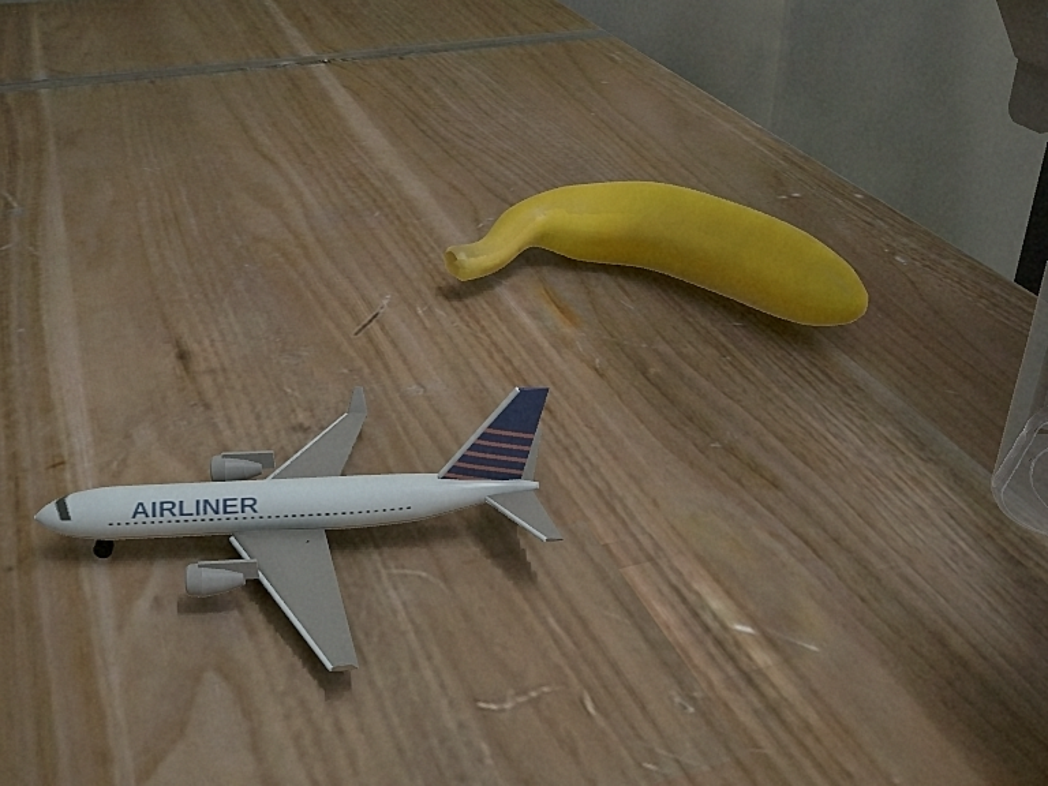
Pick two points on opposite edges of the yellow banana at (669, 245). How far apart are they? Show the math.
Actual size: about 14.9 cm
Edges: (495, 223), (852, 269)
Apparent size = sqrt((852 - 495)^2 + (269 - 223)^2) = 360 px
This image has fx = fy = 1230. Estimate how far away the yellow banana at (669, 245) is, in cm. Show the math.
Distance from the camera = focal length * actual size / apparent size = 1230 * 14.9 / 360 = 50.9 cm
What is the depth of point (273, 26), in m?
0.89
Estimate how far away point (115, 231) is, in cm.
57.4
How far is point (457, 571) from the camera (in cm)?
36.4
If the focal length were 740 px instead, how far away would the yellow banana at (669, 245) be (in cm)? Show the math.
Distance from the camera = focal length * actual size / apparent size = 740 * 14.9 / 360 = 30.6 cm
